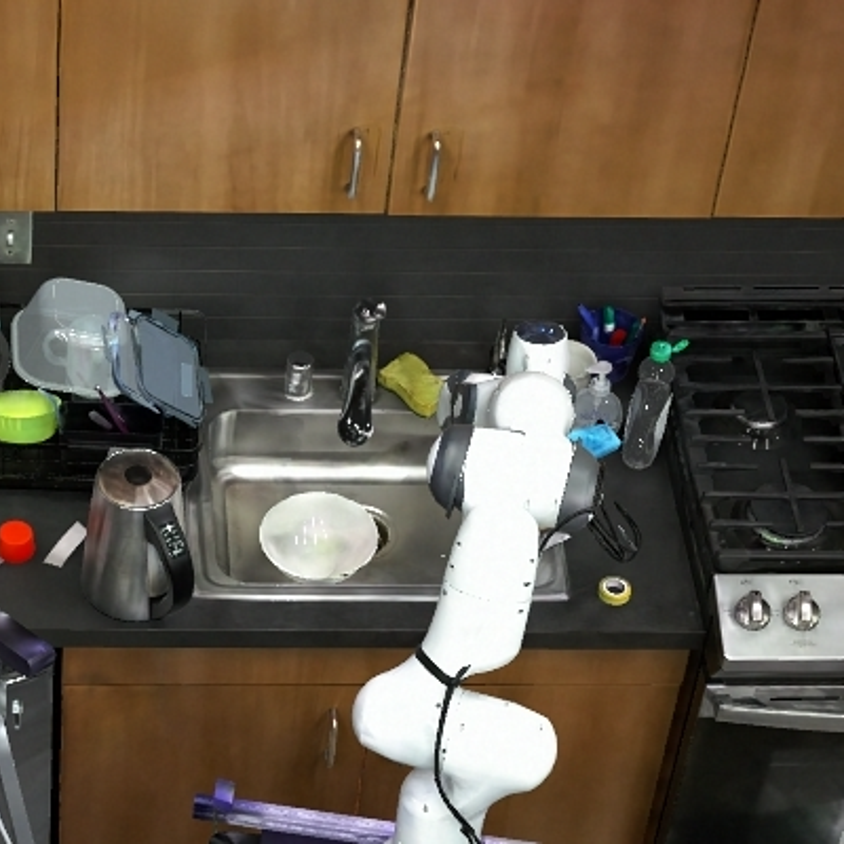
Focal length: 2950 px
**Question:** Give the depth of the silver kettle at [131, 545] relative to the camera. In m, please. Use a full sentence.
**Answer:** In camera coordinates, the silver kettle at [131, 545] has a depth of 4.1 m.

